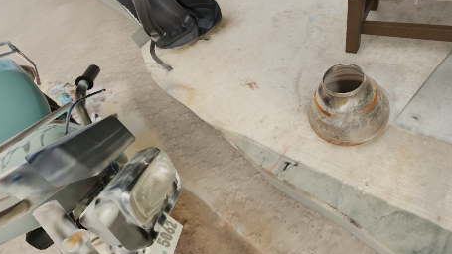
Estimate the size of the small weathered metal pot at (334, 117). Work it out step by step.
Real size ≈ 23.3 cm
Edge pixels: (315, 86), (382, 130)
Size in the image = √((382 − 315)² + (130 − 86)²) = 80 px
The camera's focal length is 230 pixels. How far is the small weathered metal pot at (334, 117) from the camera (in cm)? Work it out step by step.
Distance from the camera = focal length × real size ÷ size in the image = 230 × 23.3 ÷ 80 = 67.0 cm
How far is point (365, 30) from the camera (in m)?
0.817
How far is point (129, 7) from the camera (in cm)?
113.2
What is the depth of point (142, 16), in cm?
104.6
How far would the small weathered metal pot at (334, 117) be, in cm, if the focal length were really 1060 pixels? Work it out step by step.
Distance from the camera = focal length × real size ÷ size in the image = 1060 × 23.3 ÷ 80 = 308.7 cm
